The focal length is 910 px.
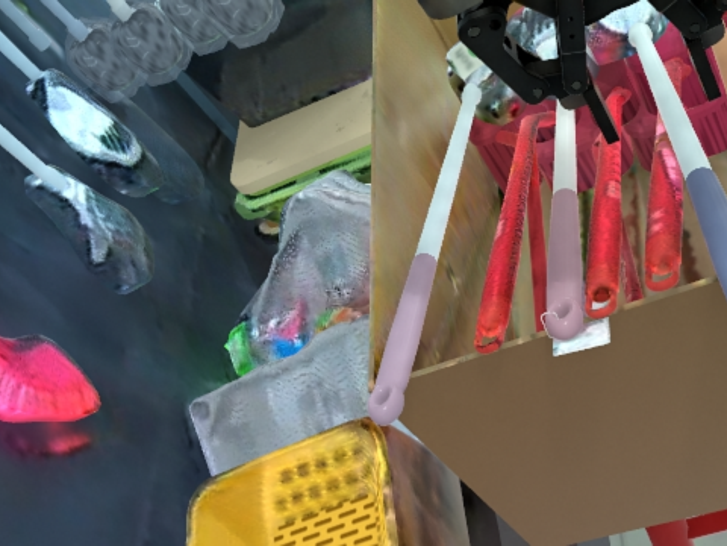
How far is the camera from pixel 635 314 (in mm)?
491

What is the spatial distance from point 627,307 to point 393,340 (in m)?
0.147

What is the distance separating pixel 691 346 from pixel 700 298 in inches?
1.76

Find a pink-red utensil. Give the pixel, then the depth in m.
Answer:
[43, 390], 0.828 m

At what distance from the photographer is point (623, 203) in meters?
0.886

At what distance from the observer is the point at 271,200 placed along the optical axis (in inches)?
50.27

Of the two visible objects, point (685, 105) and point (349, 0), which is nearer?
point (685, 105)

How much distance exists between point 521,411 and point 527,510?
0.139 metres

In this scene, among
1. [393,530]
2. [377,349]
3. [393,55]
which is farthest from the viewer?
[393,55]

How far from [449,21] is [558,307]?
0.587 m

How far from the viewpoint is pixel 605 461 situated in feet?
2.017

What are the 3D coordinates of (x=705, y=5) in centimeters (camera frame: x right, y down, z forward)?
(16.2, -12.7, 42.3)

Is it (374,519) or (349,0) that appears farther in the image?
(349,0)

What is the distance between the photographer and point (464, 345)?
723mm

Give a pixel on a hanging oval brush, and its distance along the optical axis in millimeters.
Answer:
(94, 122), 975 millimeters

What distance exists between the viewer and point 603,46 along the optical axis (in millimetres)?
756

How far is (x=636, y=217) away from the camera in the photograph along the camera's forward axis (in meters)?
0.867

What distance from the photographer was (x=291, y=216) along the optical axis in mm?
1102

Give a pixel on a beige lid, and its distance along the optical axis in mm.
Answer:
(279, 144), 1297 mm

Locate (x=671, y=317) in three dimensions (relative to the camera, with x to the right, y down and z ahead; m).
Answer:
(0.169, 0.025, 0.492)
